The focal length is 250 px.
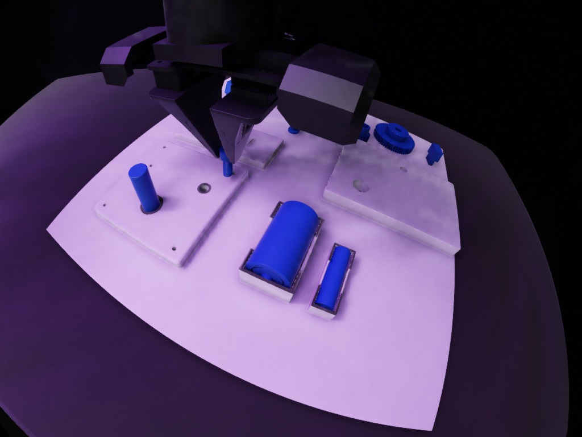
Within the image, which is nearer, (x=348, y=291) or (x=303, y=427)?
(x=303, y=427)

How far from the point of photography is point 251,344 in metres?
0.14

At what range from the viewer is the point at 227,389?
12.9 centimetres

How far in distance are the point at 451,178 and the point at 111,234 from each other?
419 millimetres

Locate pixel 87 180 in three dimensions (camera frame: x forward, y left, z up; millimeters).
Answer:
(209, 231, 43)

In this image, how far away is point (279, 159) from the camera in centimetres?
25.4

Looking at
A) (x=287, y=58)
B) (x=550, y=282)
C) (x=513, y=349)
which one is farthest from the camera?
(x=550, y=282)

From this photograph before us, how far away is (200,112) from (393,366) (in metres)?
0.22

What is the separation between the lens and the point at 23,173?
19.7cm

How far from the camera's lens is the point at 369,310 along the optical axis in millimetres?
169

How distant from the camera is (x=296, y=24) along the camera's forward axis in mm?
142

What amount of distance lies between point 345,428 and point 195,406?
3.96 inches

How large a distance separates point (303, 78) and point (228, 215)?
13.7 cm

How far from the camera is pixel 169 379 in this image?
124 millimetres

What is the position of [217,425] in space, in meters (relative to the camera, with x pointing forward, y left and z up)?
(0.112, 0.047, -0.132)

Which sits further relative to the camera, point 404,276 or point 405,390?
point 404,276

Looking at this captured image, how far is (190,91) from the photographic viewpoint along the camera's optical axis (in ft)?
0.43
